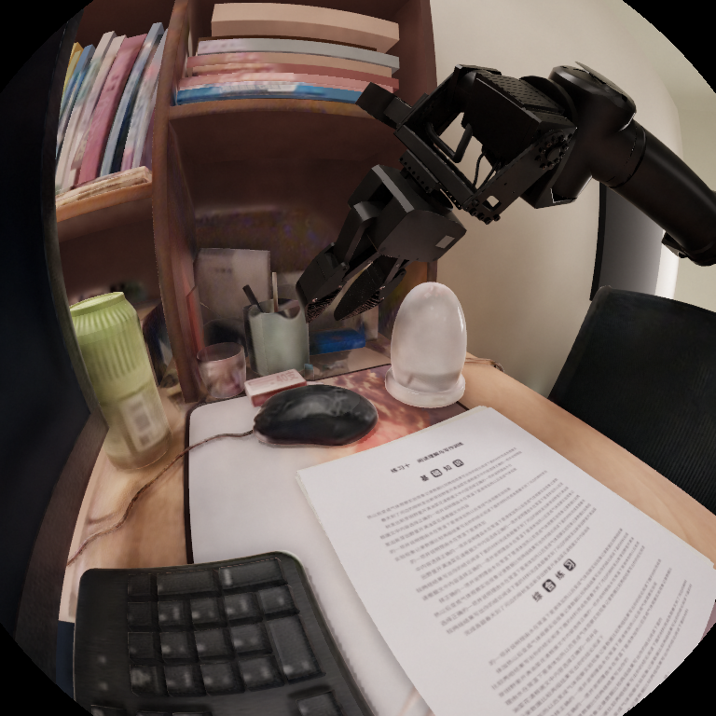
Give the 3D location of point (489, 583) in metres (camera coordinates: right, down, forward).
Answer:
(0.077, 0.131, 0.133)

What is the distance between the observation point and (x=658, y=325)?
0.244 meters

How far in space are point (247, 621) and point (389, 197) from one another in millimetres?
280

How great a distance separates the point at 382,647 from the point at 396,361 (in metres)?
0.273

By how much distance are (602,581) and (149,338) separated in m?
0.532

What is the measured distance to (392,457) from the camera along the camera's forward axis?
9.61 inches

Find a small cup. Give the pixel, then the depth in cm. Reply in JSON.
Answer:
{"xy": [215, 372], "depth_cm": 32.8}

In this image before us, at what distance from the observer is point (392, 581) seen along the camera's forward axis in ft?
0.465

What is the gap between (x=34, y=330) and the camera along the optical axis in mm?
105

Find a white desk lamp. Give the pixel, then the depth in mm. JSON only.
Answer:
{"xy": [427, 355], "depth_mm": 309}

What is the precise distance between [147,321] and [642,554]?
0.579 meters

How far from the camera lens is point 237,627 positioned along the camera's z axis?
100mm

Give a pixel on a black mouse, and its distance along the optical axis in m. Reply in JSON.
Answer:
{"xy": [309, 412], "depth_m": 0.268}

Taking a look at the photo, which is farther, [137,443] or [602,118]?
[137,443]

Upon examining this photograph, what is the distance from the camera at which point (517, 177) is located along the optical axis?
0.502 ft

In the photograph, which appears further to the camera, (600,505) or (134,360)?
(134,360)

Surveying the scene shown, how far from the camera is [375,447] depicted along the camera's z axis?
0.889 ft

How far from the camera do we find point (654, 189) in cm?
14.0

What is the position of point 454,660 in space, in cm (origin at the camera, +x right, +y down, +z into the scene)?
(4.7, 14.8, 9.2)
